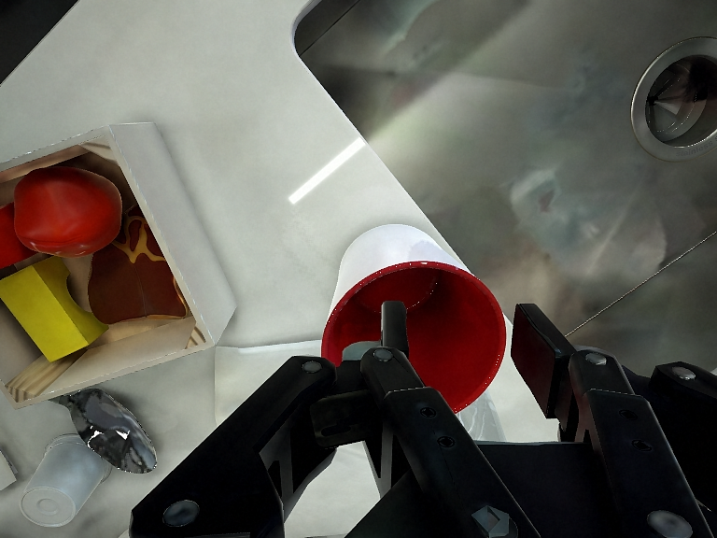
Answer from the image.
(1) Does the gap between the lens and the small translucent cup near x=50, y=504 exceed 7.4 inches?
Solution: Yes
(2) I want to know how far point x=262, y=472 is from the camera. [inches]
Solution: Estimated at 3.2 inches.
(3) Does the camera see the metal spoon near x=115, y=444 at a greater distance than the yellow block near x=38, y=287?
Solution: Yes
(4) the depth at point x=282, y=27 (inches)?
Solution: The camera is 10.8 inches from point x=282, y=27.
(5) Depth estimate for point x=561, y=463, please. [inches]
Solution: It's roughly 3.5 inches from the lens.
